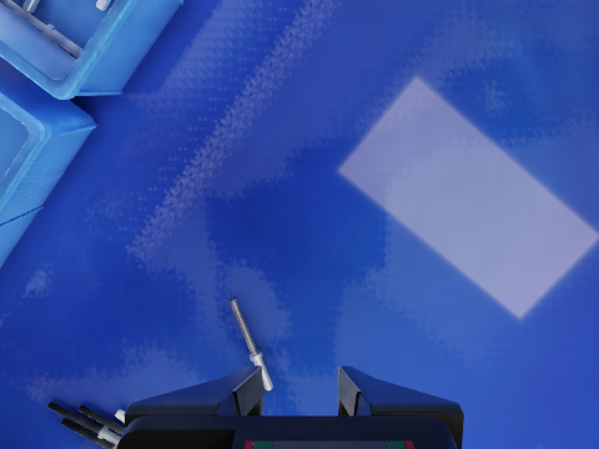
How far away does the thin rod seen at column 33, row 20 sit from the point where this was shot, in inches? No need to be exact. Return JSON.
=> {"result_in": 9}
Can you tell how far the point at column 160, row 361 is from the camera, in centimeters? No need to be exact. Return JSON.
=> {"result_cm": 27}
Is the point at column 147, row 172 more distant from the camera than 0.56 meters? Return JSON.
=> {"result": false}
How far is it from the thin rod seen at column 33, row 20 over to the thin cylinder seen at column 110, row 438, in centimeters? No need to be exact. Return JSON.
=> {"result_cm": 19}
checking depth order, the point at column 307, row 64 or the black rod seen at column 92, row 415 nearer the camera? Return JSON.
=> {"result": "point at column 307, row 64"}
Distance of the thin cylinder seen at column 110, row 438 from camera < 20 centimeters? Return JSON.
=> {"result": false}
